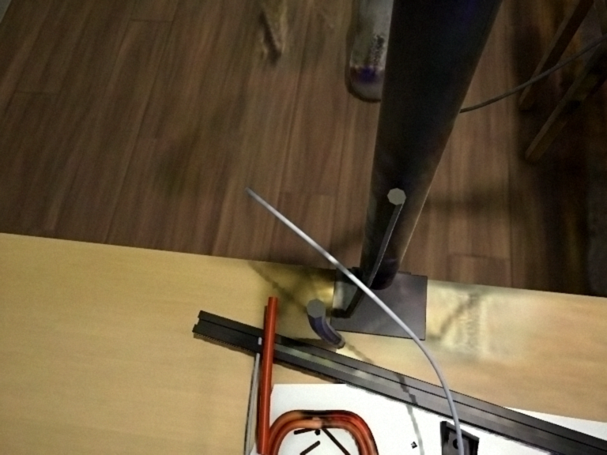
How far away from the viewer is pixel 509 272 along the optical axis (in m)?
1.182

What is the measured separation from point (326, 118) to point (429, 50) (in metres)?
1.262

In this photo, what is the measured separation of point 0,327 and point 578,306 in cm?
54.6

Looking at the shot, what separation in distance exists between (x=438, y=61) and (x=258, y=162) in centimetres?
121.2

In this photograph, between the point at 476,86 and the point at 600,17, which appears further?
the point at 476,86

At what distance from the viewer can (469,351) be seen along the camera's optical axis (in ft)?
1.385

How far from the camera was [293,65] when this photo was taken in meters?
1.473

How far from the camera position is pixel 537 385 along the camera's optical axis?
407 mm

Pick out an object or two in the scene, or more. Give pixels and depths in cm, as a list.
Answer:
- orange cord (307,419): 38.8 cm

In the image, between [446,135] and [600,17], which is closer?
[446,135]

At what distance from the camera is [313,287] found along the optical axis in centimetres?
45.4

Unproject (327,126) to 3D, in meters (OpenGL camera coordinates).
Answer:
(0.070, 0.293, -1.381)

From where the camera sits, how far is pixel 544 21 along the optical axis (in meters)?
1.464

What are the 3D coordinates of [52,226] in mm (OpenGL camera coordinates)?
(-702, 3, -1327)

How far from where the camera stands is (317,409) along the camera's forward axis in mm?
402

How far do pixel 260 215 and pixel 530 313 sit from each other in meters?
0.927

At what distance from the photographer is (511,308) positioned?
1.422ft

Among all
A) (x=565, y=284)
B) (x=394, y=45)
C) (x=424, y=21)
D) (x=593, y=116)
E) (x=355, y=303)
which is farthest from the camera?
(x=593, y=116)
